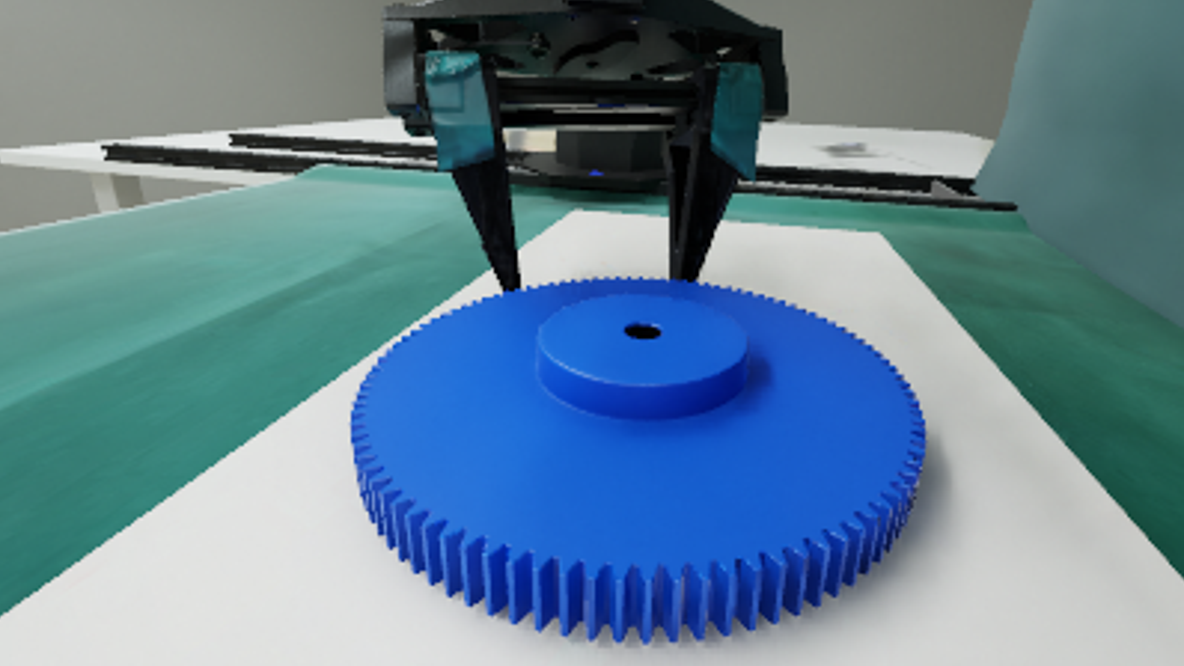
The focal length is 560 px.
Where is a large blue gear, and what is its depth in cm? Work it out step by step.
Pixel: (578, 489)
Endpoints: (354, 460), (921, 460)
Span in the image = 921 − 354 = 567 px
Real span ≈ 12.2 cm
Distance = focal length × real span / span in the image = 560 × 12.2 / 567 = 12.0 cm
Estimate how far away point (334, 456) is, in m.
0.140
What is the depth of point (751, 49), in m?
0.235
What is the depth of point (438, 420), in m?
0.131
